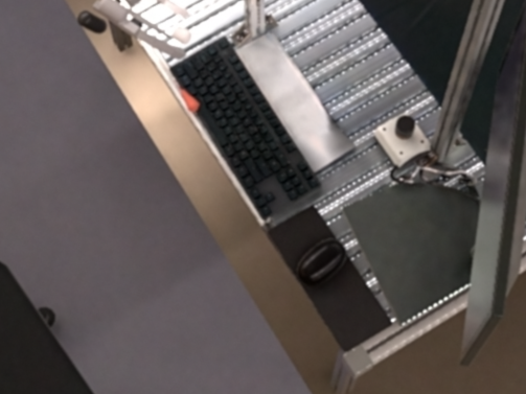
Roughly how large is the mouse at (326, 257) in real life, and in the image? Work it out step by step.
Physical span ≈ 10.3 cm
Opposite edges: (300, 281), (342, 244)
Span in the image = √((342 − 300)² + (281 − 244)²) = 56 px
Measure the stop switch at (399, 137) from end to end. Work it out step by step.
Physical span ≈ 9.0 cm
Opposite edges: (388, 121), (415, 160)
Span in the image = √((415 − 388)² + (160 − 121)²) = 47 px
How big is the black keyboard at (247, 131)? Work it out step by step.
Physical span ≈ 36.0 cm
Opposite edges: (197, 50), (293, 205)
Span in the image = √((293 − 197)² + (205 − 50)²) = 182 px
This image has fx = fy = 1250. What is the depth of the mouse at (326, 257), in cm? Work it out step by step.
Distance = focal length × physical span ÷ span in the image = 1250 × 10.3 ÷ 56 = 229.9 cm
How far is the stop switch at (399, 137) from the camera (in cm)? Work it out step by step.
Distance = focal length × physical span ÷ span in the image = 1250 × 9.0 ÷ 47 = 239.4 cm
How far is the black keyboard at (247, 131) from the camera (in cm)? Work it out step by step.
Distance = focal length × physical span ÷ span in the image = 1250 × 36.0 ÷ 182 = 247.3 cm
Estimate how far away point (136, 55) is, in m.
3.278
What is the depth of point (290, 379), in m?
2.934
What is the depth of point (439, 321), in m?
2.234
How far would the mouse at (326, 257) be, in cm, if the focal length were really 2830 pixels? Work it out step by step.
Distance = focal length × physical span ÷ span in the image = 2830 × 10.3 ÷ 56 = 520.5 cm
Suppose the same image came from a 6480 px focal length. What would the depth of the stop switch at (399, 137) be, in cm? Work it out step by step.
Distance = focal length × physical span ÷ span in the image = 6480 × 9.0 ÷ 47 = 1240.9 cm
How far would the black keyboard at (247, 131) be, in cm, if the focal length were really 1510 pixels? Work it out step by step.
Distance = focal length × physical span ÷ span in the image = 1510 × 36.0 ÷ 182 = 298.7 cm
